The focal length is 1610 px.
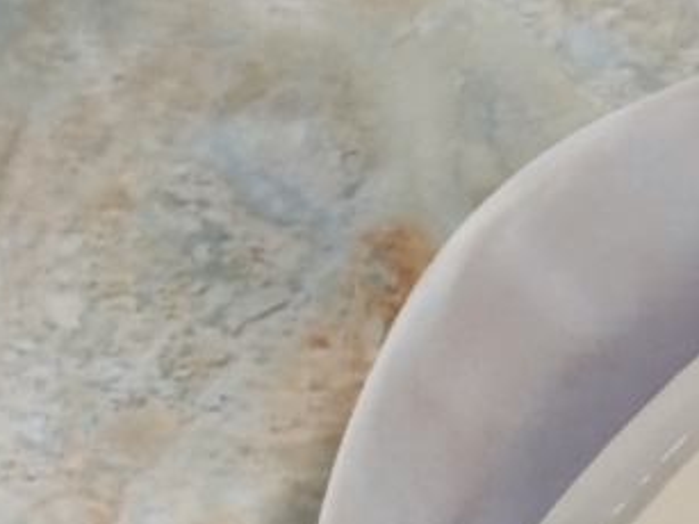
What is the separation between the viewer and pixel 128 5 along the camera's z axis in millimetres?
218

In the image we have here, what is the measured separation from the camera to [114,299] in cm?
21.8

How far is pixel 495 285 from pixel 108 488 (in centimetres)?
14.1

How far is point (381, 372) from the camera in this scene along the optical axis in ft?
0.335

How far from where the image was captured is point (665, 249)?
0.215 feet

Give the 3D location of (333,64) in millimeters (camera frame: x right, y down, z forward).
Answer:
(-2, -27, 220)

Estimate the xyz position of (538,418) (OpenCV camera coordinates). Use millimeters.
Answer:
(7, 6, 61)

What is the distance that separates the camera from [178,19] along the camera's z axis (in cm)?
21.8

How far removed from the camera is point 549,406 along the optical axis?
0.200 ft

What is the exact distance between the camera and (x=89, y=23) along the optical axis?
218mm

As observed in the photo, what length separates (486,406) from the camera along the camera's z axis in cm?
7.0

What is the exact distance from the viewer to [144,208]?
21.8cm

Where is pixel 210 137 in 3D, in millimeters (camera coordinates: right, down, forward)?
(-19, -17, 219)

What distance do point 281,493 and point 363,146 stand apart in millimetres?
48

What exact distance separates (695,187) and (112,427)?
0.511 feet
